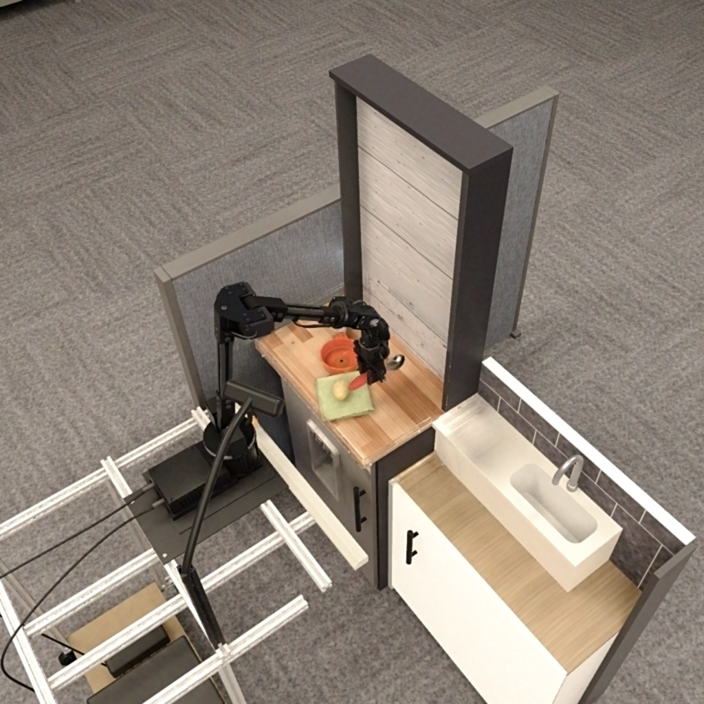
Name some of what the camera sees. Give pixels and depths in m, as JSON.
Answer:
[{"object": "white cupboard", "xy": [493, 650], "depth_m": 1.514}]

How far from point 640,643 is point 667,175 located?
1.840m

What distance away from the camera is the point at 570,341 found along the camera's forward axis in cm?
242.9

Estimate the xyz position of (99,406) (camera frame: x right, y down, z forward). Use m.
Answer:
(-0.750, 0.162, 2.323)

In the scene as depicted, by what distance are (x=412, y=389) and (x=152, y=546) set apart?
57.3cm

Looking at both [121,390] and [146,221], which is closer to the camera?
[121,390]

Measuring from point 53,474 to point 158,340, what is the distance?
535 mm

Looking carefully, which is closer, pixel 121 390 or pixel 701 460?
pixel 701 460

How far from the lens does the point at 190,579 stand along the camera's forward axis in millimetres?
1055

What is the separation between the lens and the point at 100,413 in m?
2.306

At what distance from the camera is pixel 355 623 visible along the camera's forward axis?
1867mm

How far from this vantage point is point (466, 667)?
67.46 inches

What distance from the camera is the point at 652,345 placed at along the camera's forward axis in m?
2.406

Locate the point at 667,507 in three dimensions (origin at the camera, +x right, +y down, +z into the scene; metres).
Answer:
(0.825, 0.405, 2.041)

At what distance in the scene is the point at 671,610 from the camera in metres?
1.862

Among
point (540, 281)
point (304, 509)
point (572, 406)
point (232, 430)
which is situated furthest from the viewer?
point (540, 281)

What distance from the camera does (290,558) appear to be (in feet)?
6.503

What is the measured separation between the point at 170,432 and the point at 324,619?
655 millimetres
